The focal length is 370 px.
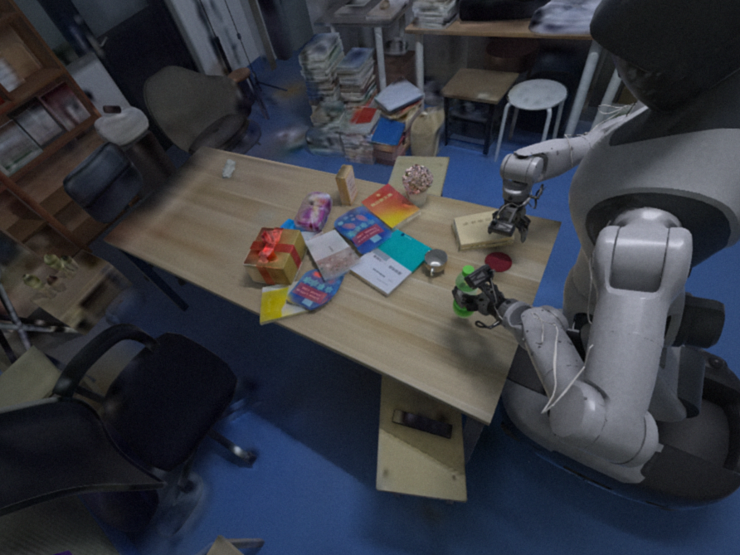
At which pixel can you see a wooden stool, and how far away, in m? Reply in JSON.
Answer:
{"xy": [401, 457], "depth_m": 1.302}

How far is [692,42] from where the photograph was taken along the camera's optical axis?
0.587 meters

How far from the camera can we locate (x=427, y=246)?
143.4 centimetres

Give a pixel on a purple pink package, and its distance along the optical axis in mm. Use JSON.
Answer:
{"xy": [309, 212], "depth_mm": 1577}

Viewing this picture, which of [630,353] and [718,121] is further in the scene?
[718,121]

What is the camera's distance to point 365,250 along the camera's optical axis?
57.53 inches

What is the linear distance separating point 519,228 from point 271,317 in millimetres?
903

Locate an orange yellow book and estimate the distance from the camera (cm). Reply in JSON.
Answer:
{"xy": [385, 200], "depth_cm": 160.4}

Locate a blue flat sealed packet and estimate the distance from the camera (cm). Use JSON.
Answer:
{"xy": [361, 234], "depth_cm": 150.3}

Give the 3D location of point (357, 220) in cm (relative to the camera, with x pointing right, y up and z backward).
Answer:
(-5.5, 24.2, -155.1)

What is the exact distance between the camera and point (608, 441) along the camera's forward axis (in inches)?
23.15

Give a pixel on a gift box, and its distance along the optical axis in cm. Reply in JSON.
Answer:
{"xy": [271, 261], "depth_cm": 135.3}

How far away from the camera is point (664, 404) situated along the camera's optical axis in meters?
1.213

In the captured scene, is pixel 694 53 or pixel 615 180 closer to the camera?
pixel 694 53

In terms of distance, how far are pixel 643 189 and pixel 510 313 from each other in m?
0.369

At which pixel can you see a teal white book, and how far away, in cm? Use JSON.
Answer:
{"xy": [386, 270], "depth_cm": 139.9}

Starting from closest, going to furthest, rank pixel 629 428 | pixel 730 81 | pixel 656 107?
1. pixel 629 428
2. pixel 730 81
3. pixel 656 107

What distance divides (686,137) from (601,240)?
207mm

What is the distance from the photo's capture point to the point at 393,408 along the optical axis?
140.1 centimetres

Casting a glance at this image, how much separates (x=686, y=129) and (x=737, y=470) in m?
1.245

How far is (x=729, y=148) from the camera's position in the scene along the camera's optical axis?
656mm

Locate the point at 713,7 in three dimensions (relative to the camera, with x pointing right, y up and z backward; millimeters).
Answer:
(454, 362, -555)

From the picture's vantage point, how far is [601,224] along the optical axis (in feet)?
2.590
